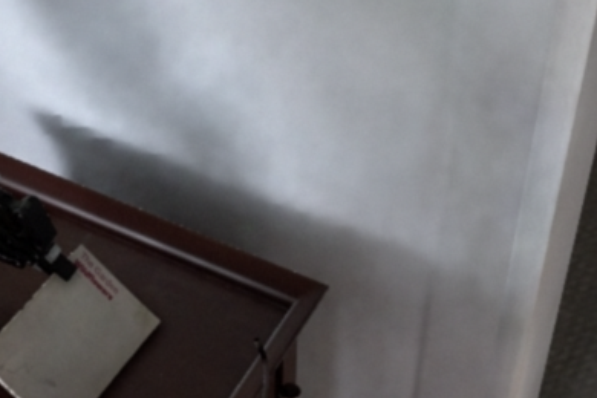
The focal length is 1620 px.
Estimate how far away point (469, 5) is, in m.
1.586
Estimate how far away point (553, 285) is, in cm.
195.3
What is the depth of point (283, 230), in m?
1.984
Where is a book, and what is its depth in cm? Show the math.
Pixel: (58, 372)
Endpoints: (27, 303), (111, 379)
Apparent size = √((111 - 27)² + (379 - 303)²) = 113 px
True size ≈ 12.3 cm
Distance = focal length · true size / apparent size = 1620 · 12.3 / 113 = 176.3 cm
